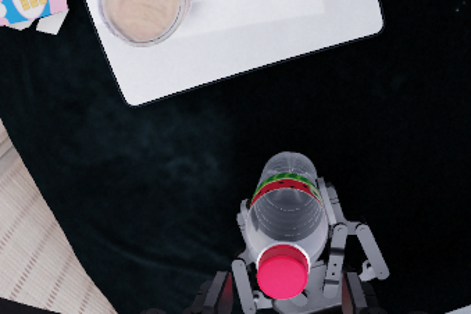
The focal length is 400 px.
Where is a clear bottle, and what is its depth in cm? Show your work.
Location: (281, 199)
Endpoints: (250, 206), (326, 216)
Span in the image = √((326 − 250)² + (216 − 206)²) = 77 px
True span ≈ 5.5 cm
Depth = focal length × true span ÷ span in the image = 400 × 5.5 ÷ 77 = 28.6 cm
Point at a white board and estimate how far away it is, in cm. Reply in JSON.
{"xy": [257, 11], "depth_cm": 40.1}
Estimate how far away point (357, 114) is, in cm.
46.6
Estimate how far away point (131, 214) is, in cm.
49.0
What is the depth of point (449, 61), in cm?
45.1
